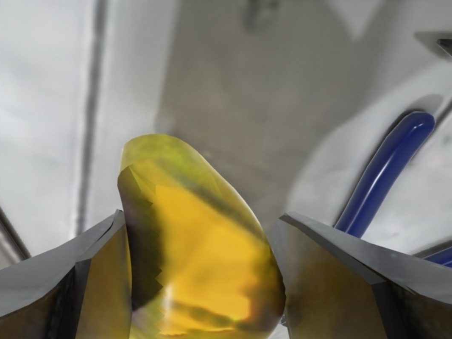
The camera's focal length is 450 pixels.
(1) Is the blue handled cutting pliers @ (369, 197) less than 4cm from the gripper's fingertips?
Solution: no
